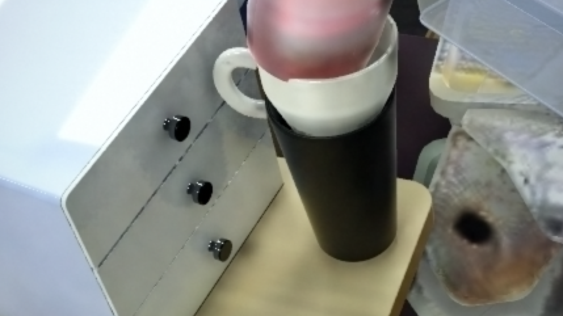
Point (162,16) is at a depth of 24.3 inches.
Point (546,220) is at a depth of 43.5 inches.
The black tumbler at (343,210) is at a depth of 25.2 inches.
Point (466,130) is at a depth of 46.0 inches.
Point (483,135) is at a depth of 45.7 inches.
